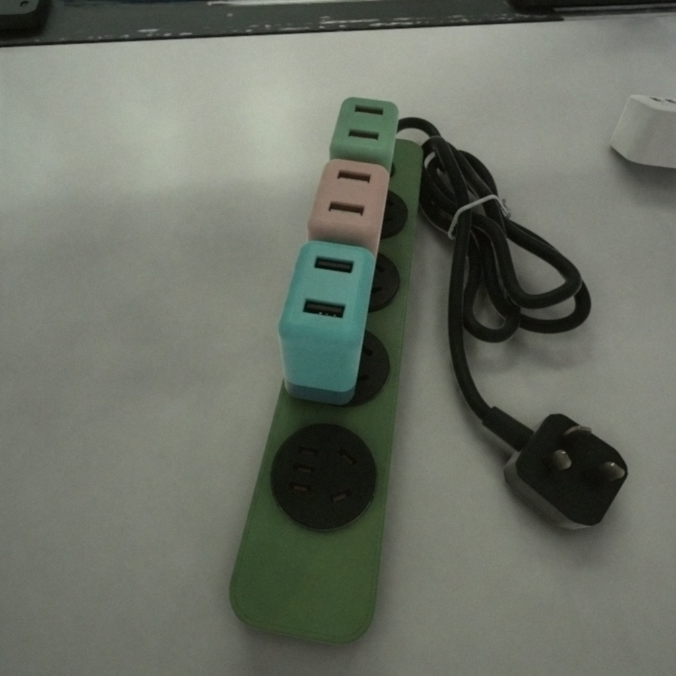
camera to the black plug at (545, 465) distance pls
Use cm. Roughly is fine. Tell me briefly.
About 17 centimetres.
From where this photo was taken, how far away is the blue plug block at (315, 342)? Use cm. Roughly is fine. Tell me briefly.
Estimated at 13 centimetres.
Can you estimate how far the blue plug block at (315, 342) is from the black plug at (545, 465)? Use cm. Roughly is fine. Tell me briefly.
11 centimetres or so.
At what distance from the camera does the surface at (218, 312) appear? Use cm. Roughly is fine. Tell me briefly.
Its depth is about 23 centimetres.
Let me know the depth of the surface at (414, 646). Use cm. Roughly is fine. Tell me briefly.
Looks like 16 centimetres.
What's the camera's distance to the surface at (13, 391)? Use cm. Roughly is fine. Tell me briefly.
The camera is 20 centimetres from the surface at (13, 391).
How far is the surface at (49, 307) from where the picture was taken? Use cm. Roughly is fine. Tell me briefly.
Estimated at 23 centimetres.
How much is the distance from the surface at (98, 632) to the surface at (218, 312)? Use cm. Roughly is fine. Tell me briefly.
It comes to 14 centimetres.
